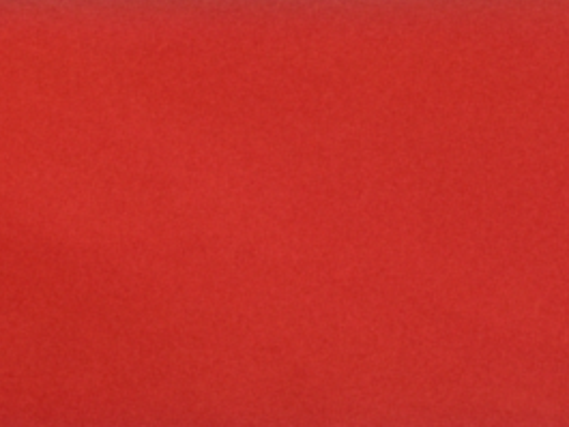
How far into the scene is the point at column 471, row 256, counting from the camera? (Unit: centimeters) About 75.6 cm.
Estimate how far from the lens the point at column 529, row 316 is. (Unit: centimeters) About 76.1 cm.
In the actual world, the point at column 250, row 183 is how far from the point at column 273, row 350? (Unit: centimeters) About 3.6 cm.
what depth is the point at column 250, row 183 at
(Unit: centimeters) About 75.3 cm.
